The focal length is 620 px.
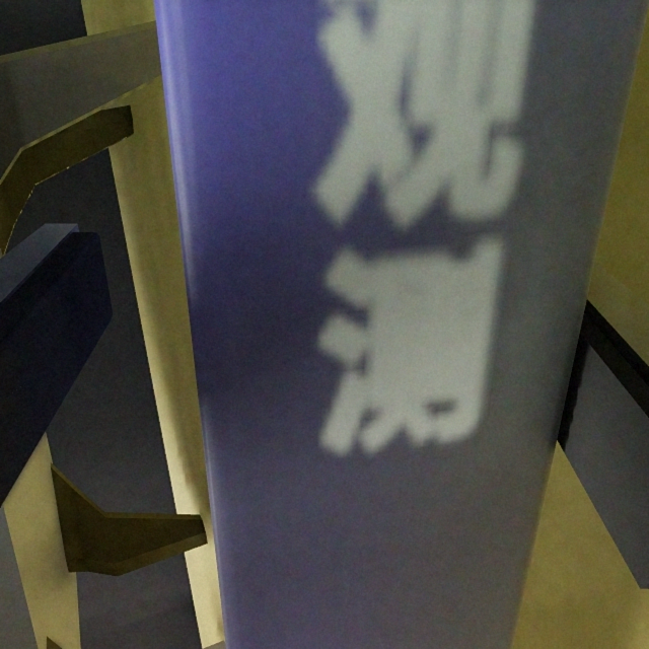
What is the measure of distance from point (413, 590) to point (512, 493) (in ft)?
0.048

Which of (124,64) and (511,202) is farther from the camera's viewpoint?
(124,64)

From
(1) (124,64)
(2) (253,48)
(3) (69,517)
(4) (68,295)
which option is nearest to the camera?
(2) (253,48)

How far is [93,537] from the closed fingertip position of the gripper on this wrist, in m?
0.519

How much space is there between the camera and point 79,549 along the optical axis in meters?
0.516

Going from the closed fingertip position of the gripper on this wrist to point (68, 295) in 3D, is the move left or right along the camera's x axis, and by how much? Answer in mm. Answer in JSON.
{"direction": "left", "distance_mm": 25}

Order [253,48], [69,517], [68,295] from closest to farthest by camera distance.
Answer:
[253,48]
[68,295]
[69,517]

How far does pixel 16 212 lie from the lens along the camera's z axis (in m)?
0.493

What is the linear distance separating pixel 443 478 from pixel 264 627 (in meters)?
0.024

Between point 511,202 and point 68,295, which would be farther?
point 68,295

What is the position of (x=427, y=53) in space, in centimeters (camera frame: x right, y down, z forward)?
(0.7, -1.7, 4.0)

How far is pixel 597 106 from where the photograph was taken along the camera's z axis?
44mm

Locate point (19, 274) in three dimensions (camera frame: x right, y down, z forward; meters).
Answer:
(-0.032, -0.005, 0.065)

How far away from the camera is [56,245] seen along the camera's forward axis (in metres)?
0.072

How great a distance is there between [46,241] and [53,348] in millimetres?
16

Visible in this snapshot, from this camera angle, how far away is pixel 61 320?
66mm

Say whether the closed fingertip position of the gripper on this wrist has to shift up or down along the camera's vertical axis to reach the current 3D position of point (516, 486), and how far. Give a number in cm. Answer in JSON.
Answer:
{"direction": "down", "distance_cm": 2.2}

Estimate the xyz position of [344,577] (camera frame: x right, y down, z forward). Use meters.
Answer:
(0.002, 0.025, 0.061)

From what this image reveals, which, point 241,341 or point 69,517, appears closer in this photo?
point 241,341

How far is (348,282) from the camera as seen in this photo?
0.046 meters

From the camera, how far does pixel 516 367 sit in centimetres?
5.3

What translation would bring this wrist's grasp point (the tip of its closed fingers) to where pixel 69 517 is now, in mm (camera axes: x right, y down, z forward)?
(-212, 169, 442)

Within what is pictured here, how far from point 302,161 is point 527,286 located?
21 millimetres

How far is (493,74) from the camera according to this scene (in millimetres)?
42

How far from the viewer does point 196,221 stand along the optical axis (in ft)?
0.139
